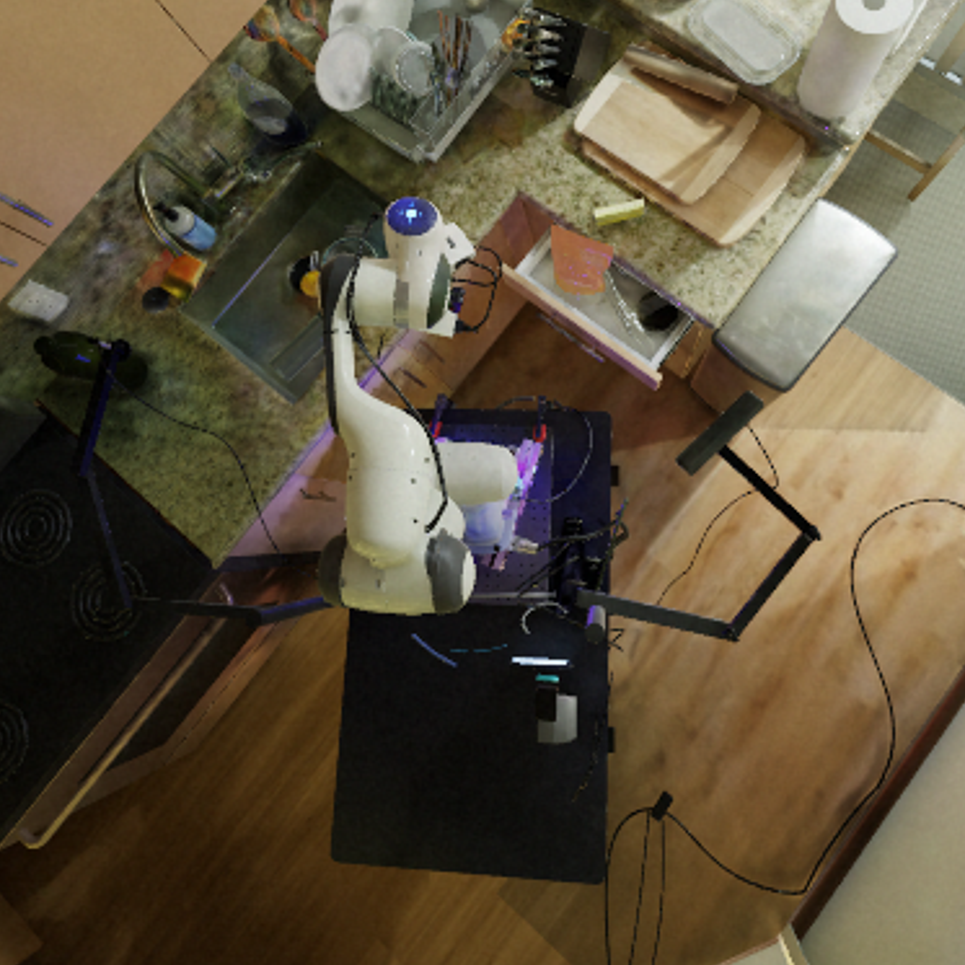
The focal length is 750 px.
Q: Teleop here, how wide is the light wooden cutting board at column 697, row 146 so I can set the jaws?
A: 0.24 m
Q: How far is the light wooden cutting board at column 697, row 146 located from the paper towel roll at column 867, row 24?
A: 0.45 m
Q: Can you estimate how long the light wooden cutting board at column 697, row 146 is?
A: 0.37 m
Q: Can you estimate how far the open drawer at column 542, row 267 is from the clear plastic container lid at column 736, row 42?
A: 0.66 m
